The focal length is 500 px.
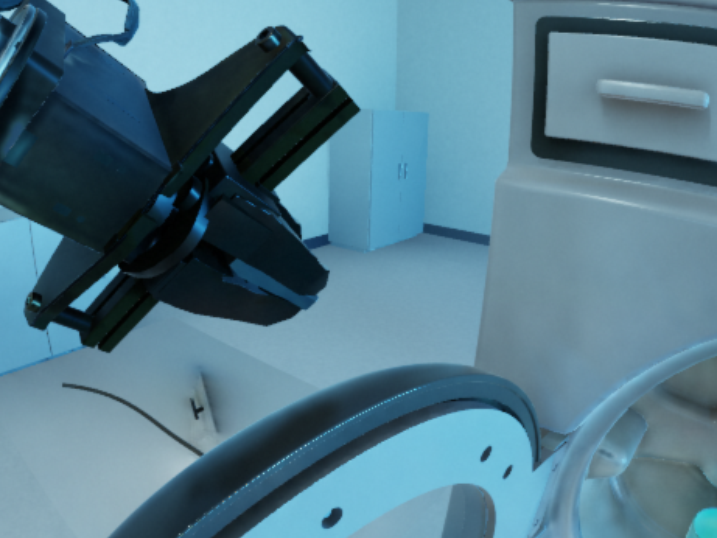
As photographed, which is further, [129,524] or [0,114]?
[129,524]

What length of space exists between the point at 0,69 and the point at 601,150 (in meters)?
0.22

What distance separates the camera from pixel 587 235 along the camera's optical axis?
20.6 centimetres

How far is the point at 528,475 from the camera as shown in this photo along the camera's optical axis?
21.0cm

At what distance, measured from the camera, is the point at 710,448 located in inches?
11.01

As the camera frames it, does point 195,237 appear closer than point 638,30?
Yes

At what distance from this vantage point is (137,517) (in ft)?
0.32

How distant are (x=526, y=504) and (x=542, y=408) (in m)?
0.05

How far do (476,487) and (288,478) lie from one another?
11.0 centimetres

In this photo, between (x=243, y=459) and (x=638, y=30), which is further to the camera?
(x=638, y=30)

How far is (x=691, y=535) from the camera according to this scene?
259mm

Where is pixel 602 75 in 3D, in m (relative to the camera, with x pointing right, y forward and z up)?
(0.110, 0.193, 0.086)

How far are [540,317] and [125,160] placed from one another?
19.8 cm

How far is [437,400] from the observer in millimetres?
141

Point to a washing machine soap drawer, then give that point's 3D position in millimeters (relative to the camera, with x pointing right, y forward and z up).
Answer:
(629, 90), at (113, 177, 73)

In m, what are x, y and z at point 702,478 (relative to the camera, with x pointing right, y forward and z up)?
(0.268, 0.299, -0.161)

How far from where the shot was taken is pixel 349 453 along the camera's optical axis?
0.389ft

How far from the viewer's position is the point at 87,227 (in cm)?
9.6
